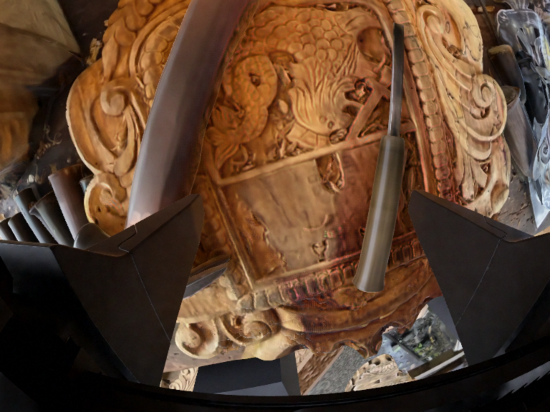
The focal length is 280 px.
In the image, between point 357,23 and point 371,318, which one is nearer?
point 357,23

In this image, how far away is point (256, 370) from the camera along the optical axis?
1.210 ft

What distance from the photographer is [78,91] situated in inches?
6.96

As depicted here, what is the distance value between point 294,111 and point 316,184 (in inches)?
2.10

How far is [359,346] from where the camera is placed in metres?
0.24

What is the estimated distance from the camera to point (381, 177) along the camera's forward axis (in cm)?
18.5

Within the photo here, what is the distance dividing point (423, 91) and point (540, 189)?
10.95 inches

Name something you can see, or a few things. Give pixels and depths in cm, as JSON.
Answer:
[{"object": "olive-brown handled chisel", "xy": [379, 201], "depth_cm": 18.7}]

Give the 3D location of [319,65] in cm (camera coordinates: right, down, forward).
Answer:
(3.1, -9.8, 17.8)

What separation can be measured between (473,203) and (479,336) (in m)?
0.19

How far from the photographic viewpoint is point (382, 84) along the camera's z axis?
0.18 metres

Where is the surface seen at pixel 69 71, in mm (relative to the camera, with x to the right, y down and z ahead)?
(-218, -142, 218)

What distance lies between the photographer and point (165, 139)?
0.17 metres

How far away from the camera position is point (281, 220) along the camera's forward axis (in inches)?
8.01

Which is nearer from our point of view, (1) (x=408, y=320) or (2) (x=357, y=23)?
(2) (x=357, y=23)

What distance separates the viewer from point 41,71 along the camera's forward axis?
17.4 centimetres

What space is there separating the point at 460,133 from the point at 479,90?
0.05m

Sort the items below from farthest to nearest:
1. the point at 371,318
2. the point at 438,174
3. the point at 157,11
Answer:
the point at 371,318 → the point at 438,174 → the point at 157,11
